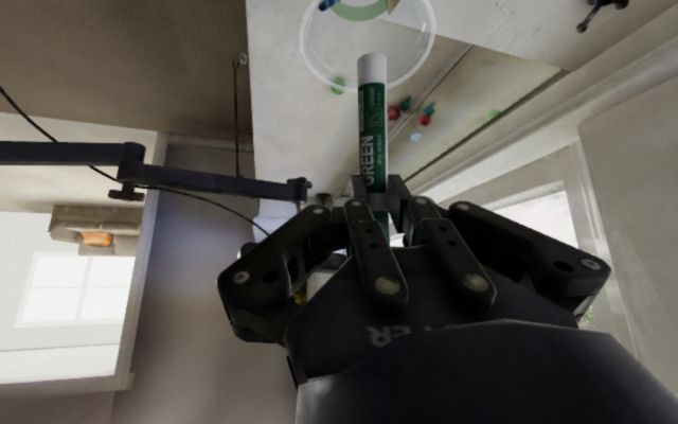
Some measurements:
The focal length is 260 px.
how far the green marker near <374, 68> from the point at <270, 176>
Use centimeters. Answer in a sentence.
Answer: Between the green marker near <374, 68> and the point at <270, 176>, the distance is 118.2 cm.
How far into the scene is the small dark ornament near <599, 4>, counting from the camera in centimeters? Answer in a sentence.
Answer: The distance between the lens and the small dark ornament near <599, 4> is 25.3 cm.
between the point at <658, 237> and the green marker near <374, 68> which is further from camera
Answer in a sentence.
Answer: Comparing the point at <658, 237> with the green marker near <374, 68>, the object at greater depth is the point at <658, 237>.
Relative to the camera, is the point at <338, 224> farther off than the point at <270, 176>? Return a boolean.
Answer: false
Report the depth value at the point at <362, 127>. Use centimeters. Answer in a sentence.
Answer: In this image, the depth of the point at <362, 127> is roughly 15.8 cm.
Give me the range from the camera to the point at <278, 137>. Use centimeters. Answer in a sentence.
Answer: The scene depth at the point at <278, 137> is 92.5 cm.
